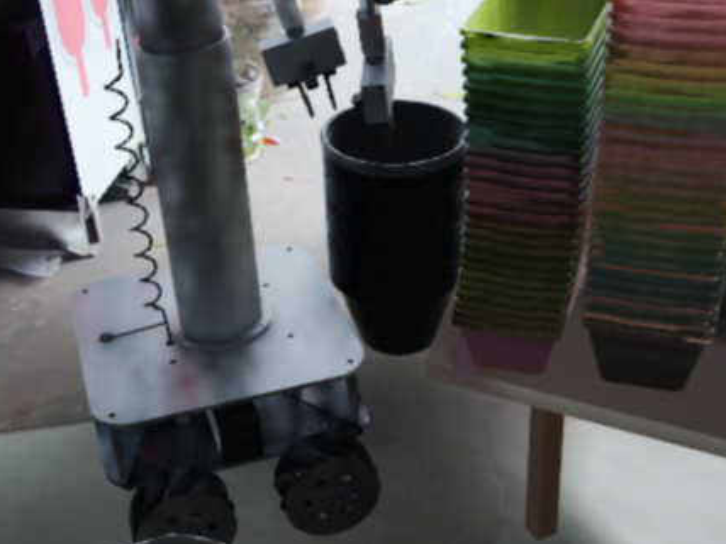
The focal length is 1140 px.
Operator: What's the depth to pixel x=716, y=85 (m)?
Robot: about 1.36m
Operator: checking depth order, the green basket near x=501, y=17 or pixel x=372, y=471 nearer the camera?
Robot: the green basket near x=501, y=17
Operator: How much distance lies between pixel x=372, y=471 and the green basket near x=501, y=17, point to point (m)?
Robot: about 0.83m
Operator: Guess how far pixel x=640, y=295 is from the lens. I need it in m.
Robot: about 1.54m
